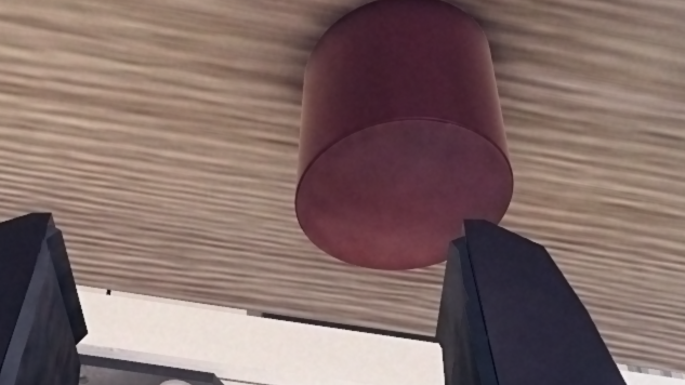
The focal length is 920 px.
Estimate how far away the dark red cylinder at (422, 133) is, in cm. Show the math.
True size ≈ 3.8 cm
Endpoints: (299, 133), (505, 133)
Size in the image = 505 - 299 = 206 px
Depth = focal length × true size / size in the image = 920 × 3.8 / 206 = 17.0 cm
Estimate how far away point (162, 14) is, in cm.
19.0
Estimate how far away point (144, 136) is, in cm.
21.2
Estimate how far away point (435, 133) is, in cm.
15.6
